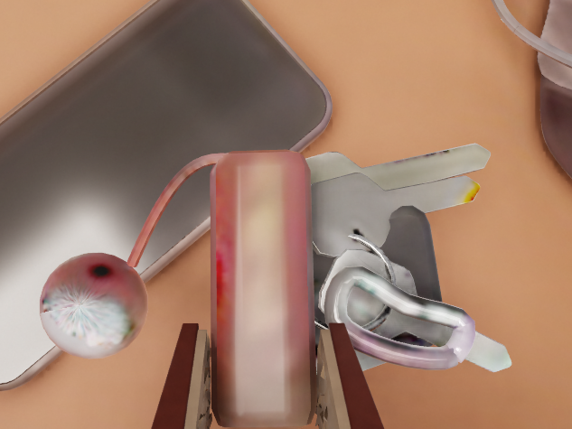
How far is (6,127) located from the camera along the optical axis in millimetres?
243

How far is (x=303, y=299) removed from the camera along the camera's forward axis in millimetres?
148

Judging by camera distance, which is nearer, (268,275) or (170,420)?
(170,420)

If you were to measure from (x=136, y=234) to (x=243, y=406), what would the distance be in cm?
11.3

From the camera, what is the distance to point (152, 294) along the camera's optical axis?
24.8cm

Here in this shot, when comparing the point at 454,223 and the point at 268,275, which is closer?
the point at 268,275

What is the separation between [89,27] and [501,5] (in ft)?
0.50

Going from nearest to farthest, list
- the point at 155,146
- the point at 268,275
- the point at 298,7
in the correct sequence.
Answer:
the point at 268,275 → the point at 155,146 → the point at 298,7

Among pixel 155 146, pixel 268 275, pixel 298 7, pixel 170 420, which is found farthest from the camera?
pixel 298 7

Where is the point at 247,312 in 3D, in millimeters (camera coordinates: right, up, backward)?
(-8, -21, -146)

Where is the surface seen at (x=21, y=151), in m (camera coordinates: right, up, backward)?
(-0.096, 0.023, -0.243)

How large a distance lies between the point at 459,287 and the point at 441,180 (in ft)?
0.29

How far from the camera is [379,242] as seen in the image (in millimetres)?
169

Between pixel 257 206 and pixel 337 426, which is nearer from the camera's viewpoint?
pixel 337 426

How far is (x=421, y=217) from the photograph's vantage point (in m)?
0.17

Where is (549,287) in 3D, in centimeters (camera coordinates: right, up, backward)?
(9.8, -2.7, -26.0)

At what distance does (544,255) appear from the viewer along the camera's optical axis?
0.26m

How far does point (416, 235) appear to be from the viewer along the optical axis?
17.1cm

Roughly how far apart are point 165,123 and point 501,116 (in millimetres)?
129

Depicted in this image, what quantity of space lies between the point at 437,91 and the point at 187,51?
9.7cm

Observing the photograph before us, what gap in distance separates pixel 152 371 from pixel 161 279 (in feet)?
0.11

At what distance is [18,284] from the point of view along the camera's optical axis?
236 mm

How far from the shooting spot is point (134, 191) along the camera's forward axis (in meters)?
0.24
